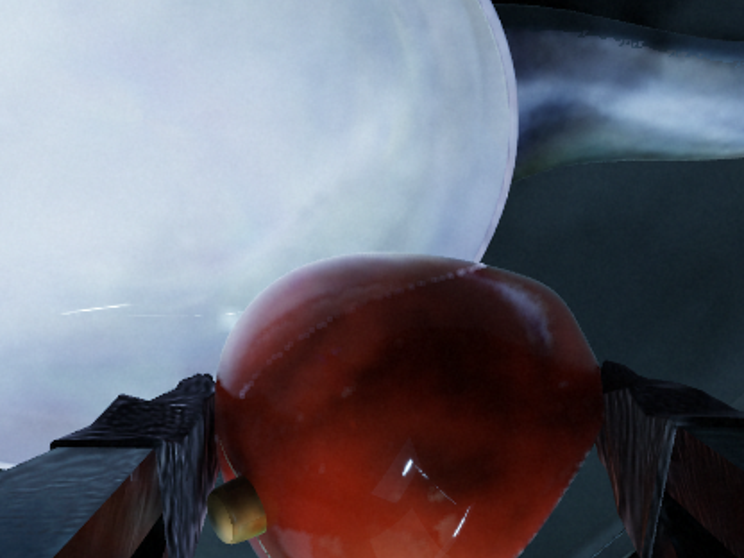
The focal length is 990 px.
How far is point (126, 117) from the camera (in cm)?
17.1
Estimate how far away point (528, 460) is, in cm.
12.5
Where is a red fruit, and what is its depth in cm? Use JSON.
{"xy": [410, 369], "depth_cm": 11.9}
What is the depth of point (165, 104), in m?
0.172
